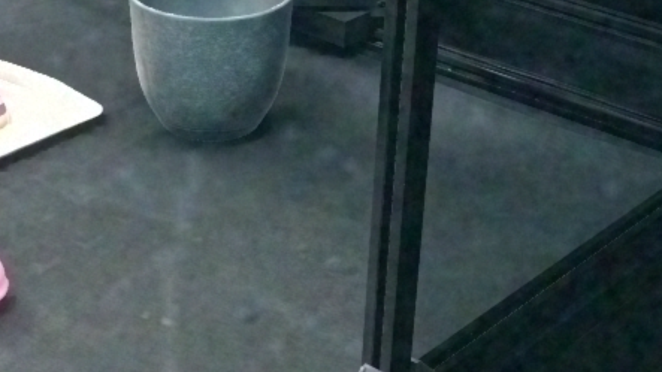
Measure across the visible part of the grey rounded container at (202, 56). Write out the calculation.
Real size ≈ 11.4 cm
Opposite edges: (134, 50), (286, 50)
Apparent size = 286 - 134 = 152 px
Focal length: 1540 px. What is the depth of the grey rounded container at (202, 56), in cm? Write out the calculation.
Depth = focal length * real size / apparent size = 1540 * 11.4 / 152 = 115.5 cm
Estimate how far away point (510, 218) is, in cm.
107.8
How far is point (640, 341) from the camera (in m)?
1.516
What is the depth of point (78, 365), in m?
0.921
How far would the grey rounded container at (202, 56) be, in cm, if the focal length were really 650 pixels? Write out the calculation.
Depth = focal length * real size / apparent size = 650 * 11.4 / 152 = 48.8 cm
